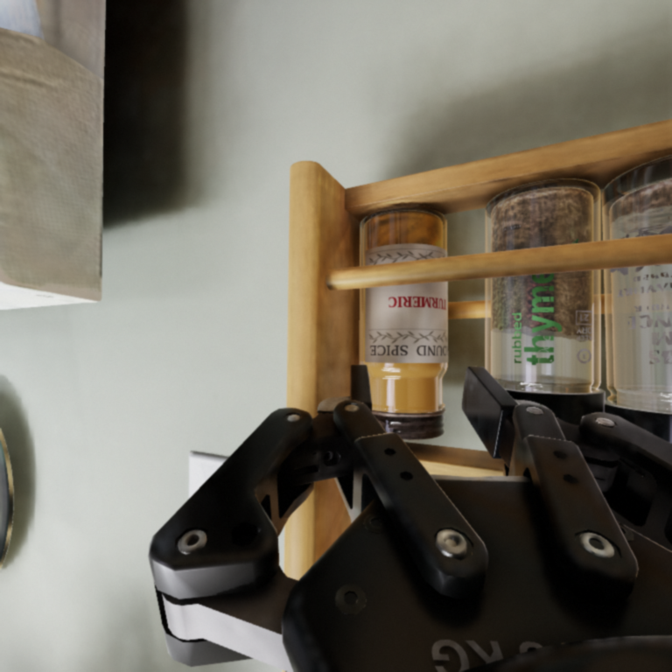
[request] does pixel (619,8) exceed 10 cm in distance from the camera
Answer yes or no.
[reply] yes
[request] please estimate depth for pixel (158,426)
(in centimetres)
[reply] Approximately 33.7 cm.
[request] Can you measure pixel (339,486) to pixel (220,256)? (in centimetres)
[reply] Approximately 24.5 cm.
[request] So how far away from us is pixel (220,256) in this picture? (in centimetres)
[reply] Close to 31.1 cm.
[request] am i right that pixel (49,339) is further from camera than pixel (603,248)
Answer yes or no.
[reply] yes
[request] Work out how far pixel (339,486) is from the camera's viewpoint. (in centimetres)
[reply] That's 11.9 cm.
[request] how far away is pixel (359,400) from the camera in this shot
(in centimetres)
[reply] Depth: 12.9 cm.
